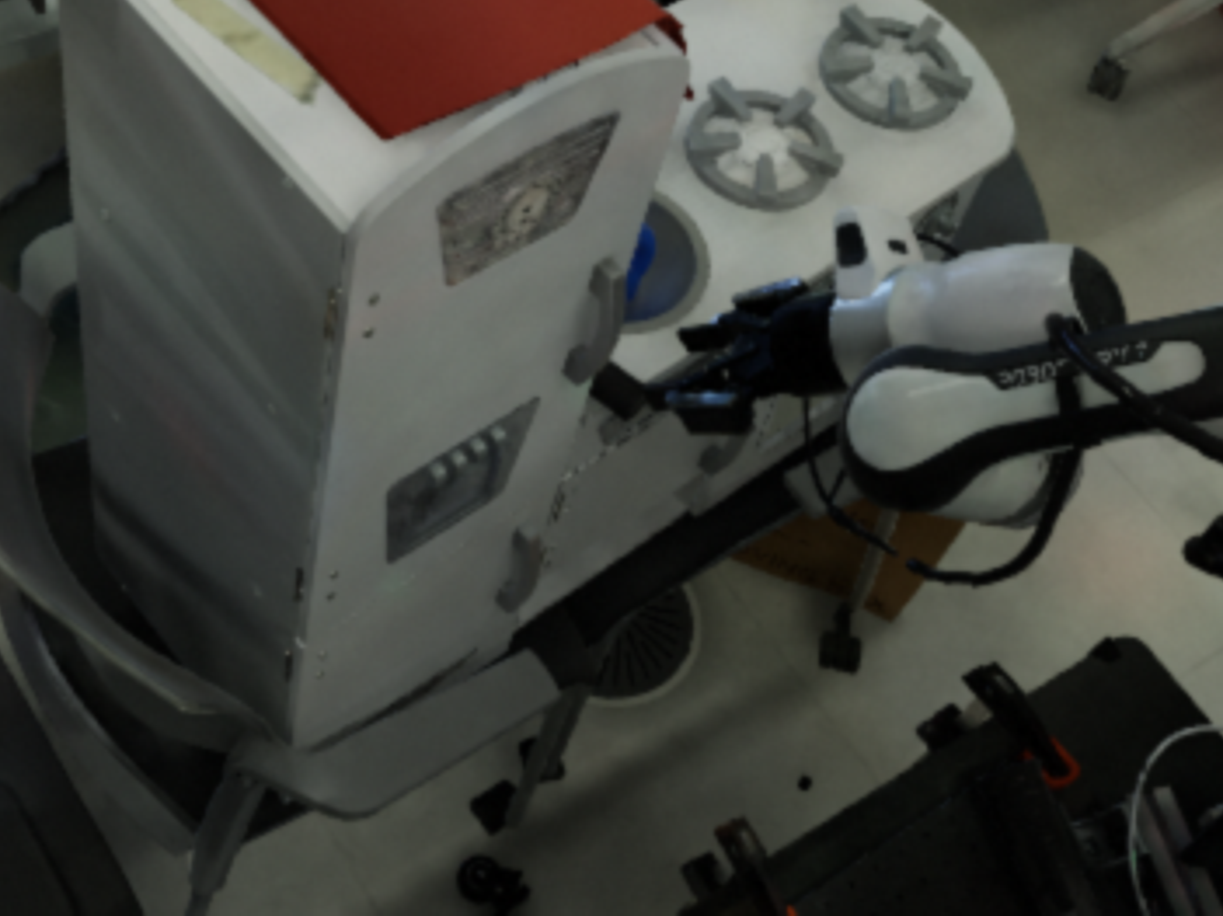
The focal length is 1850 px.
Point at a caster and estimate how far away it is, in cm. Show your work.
Pixel: (475, 882)
Edge pixels: (459, 868), (525, 901)
Apparent span = √((525 - 459)² + (901 - 868)²) = 74 px
True span ≈ 8.1 cm
Depth = focal length · true span / apparent span = 1850 · 8.1 / 74 = 202.5 cm
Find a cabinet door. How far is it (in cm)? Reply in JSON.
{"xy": [412, 471], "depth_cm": 126.5}
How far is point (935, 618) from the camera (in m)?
2.392
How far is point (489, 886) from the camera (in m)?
2.072
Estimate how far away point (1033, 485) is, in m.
1.133
